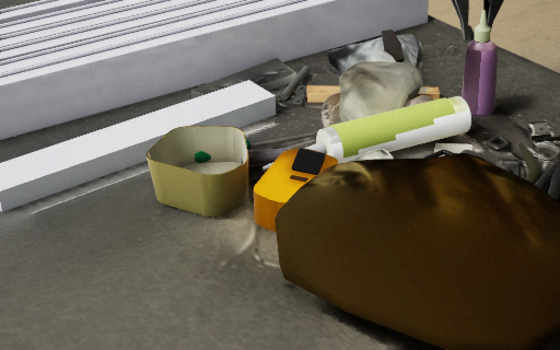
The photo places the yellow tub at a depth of 1.5 m.
